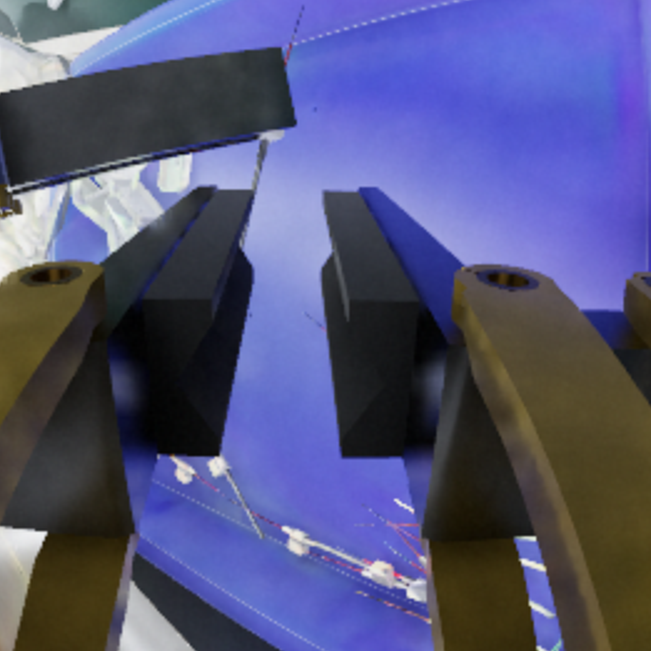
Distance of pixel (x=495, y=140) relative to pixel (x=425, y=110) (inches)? Around 1.1 inches
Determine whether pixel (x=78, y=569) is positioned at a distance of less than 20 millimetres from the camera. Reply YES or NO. NO
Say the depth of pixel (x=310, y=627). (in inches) Around 8.3 inches
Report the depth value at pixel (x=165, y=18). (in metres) Around 0.244 metres
